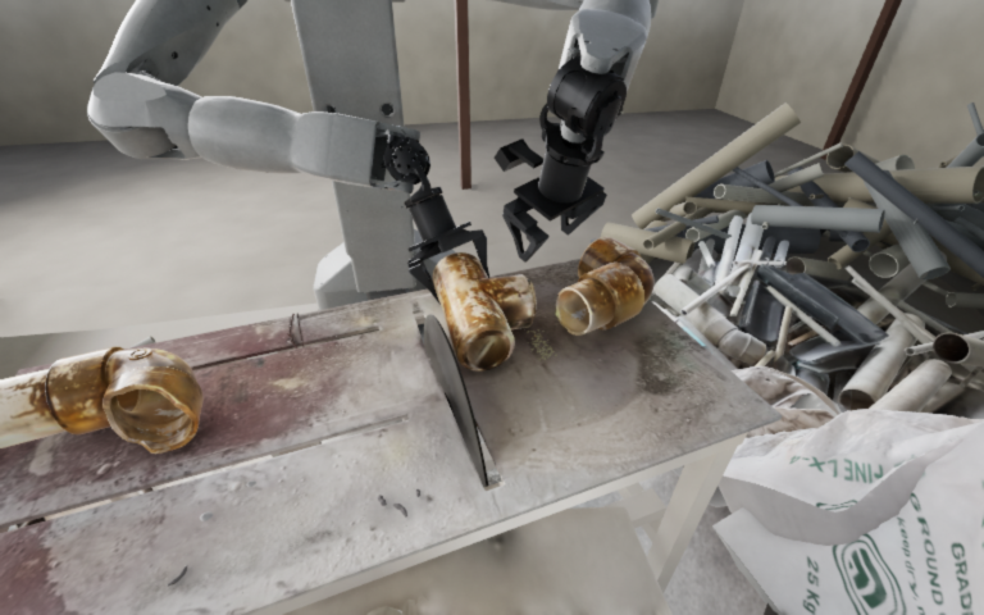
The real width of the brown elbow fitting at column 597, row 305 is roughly 10.7 centimeters.
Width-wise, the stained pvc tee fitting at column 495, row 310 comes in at 13.4 centimeters.
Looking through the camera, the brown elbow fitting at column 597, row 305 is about 66.6 centimeters away.
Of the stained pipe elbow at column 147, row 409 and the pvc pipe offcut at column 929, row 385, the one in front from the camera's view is the stained pipe elbow.
